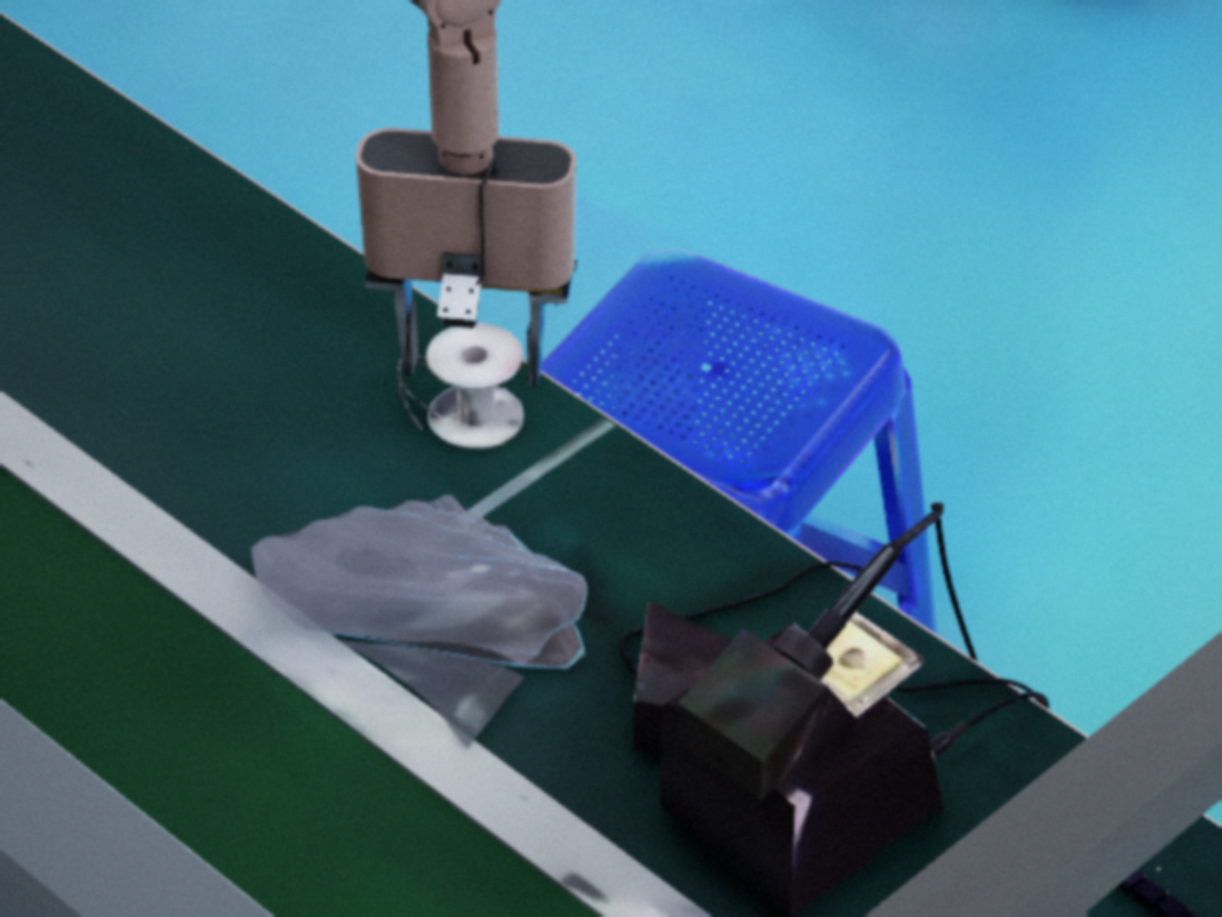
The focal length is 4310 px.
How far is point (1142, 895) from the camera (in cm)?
279.3
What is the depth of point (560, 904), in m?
2.796
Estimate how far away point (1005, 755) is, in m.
2.898
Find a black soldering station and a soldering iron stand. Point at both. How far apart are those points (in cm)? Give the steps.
Black soldering station: pixel (896, 753), depth ≈ 276.3 cm
Soldering iron stand: pixel (764, 721), depth ≈ 271.0 cm
Gap in the image plane ≈ 9.0 cm
Depth gap = 276.3 − 271.0 = 5.3 cm
Straight-line distance = √(gap in the image plane² + depth gap²) = √(9.0² + 5.3²) = 10.4 cm
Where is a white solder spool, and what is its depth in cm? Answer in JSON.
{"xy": [482, 365], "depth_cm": 309.2}
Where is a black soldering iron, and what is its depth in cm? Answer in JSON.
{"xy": [846, 608], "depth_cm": 275.8}
